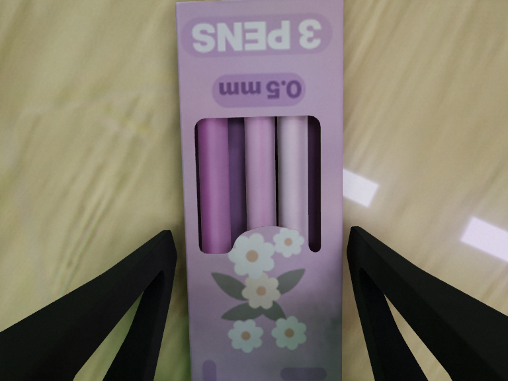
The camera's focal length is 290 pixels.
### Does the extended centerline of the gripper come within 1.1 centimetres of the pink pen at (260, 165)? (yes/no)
No

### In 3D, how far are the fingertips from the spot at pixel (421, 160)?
~7.2 centimetres

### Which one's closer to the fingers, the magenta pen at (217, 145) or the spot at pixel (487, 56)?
The magenta pen at (217, 145)

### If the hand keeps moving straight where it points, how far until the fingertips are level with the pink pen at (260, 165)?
~1.0 centimetres

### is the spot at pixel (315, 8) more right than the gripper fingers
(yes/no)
Yes

